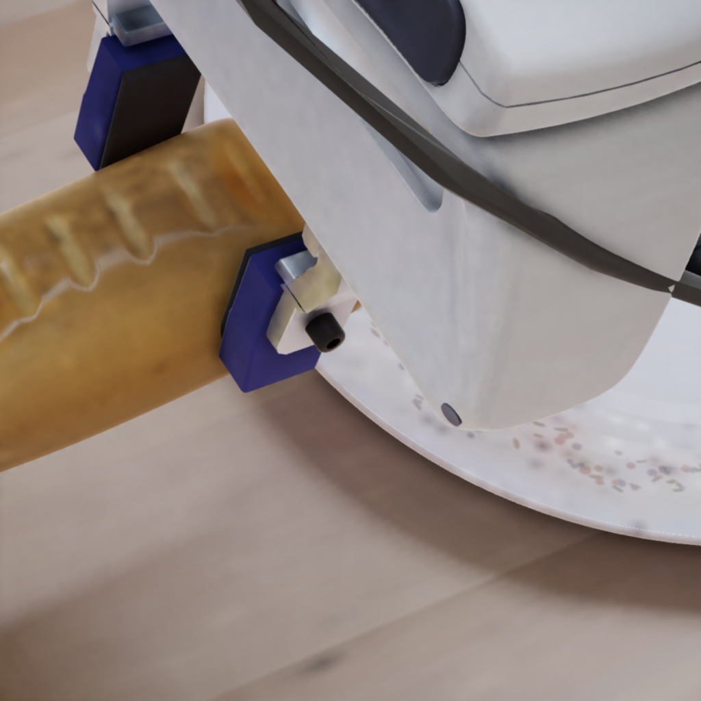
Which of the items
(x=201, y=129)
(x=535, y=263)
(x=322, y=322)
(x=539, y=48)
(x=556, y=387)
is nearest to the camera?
(x=539, y=48)

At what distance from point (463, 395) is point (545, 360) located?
0.02 meters

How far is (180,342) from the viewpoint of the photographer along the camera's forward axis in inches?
22.99

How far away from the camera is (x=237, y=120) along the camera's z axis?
0.54 m

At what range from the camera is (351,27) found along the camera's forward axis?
0.47 meters

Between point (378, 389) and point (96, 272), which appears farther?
point (378, 389)

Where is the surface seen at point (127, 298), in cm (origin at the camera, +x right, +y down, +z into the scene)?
(-4.5, -1.0, 57.9)

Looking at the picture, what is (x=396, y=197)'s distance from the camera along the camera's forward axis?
498 millimetres

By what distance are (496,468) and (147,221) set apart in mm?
138

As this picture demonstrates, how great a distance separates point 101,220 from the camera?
585 mm

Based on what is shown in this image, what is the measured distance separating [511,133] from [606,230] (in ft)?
0.09

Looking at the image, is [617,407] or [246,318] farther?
[617,407]

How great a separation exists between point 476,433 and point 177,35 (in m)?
0.18

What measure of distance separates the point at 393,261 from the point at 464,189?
0.203ft

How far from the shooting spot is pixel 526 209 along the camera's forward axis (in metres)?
0.46

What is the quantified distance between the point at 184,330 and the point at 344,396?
117 mm

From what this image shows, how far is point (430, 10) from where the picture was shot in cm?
44.5

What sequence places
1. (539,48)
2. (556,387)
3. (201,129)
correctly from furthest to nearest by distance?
(201,129) → (556,387) → (539,48)

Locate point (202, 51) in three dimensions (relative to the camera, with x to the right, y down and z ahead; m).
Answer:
(-0.028, -0.057, 0.540)

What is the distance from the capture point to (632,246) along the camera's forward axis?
1.580 ft

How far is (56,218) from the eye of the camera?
58.7cm

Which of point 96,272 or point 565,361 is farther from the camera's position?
point 96,272

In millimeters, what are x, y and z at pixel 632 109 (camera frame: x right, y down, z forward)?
(47, -40, 471)
